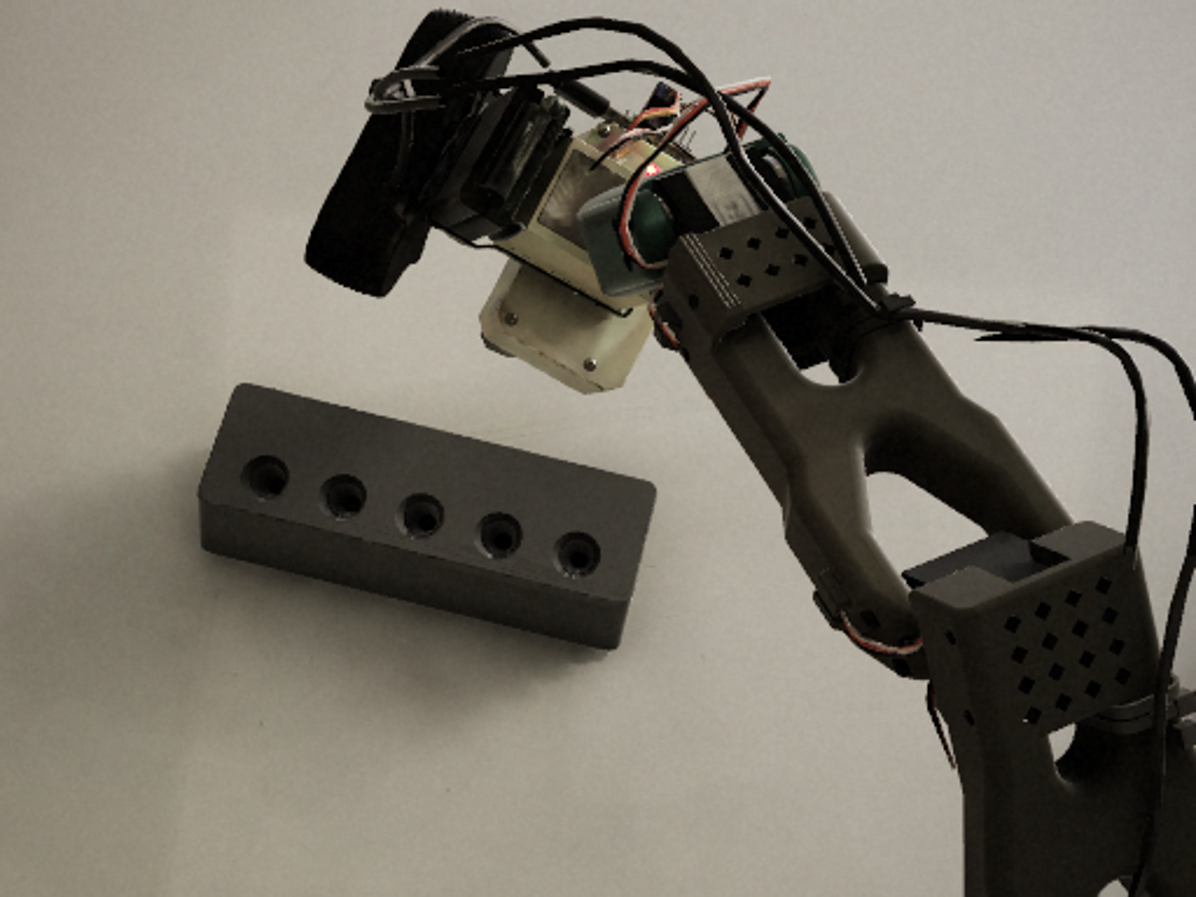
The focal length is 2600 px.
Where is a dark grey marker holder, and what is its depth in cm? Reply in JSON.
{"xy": [461, 503], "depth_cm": 85.1}
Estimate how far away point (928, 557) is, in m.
0.898
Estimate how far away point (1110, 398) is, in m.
0.941
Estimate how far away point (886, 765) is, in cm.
85.6
